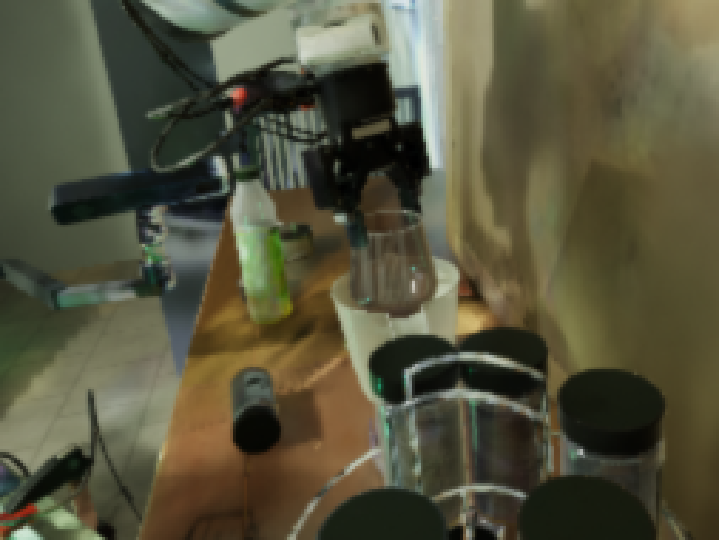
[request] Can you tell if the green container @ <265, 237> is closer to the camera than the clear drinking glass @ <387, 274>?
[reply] No
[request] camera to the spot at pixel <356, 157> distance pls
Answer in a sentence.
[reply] Seen from the camera, the spot at pixel <356, 157> lies at a depth of 607 mm.
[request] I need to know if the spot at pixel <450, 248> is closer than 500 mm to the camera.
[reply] No
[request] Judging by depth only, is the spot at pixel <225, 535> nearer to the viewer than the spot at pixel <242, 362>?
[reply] Yes
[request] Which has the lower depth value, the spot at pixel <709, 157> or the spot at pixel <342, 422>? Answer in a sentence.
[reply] Comparing how far the spot at pixel <709, 157> and the spot at pixel <342, 422> are from the camera, the nearer is the spot at pixel <709, 157>.
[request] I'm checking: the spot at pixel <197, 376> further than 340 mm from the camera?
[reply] Yes
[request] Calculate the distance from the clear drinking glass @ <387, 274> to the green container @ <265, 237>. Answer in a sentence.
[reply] As the crow flies, the clear drinking glass @ <387, 274> to the green container @ <265, 237> is 272 mm.
